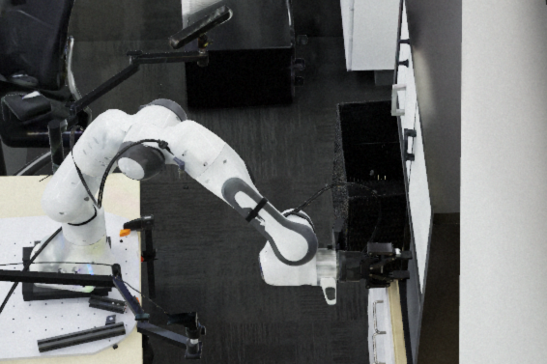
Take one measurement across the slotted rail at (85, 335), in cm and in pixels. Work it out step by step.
Real size ≈ 22.5 cm
Edges: (37, 346), (124, 327)
Apparent size = sqrt((124 - 37)^2 + (346 - 327)^2) = 89 px
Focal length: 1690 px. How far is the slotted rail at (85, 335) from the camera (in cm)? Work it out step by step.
Depth = focal length * real size / apparent size = 1690 * 22.5 / 89 = 427.2 cm
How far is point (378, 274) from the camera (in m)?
3.962
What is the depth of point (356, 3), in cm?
564.0
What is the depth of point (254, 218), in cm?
381.3
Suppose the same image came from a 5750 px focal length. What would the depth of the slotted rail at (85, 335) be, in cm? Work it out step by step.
Depth = focal length * real size / apparent size = 5750 * 22.5 / 89 = 1453.7 cm
